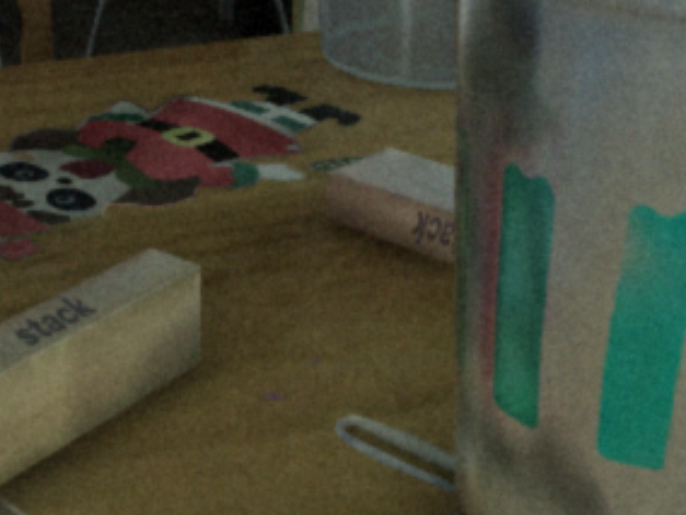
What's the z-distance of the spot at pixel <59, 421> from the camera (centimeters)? 27.2
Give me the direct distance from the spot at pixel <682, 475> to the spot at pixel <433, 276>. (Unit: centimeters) 14.4
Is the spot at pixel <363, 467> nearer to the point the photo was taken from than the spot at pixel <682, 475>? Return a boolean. False
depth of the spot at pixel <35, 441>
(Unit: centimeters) 26.7
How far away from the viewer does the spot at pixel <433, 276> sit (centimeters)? 35.3
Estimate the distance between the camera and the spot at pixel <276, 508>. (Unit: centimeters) 26.1
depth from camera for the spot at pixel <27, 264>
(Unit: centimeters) 35.0
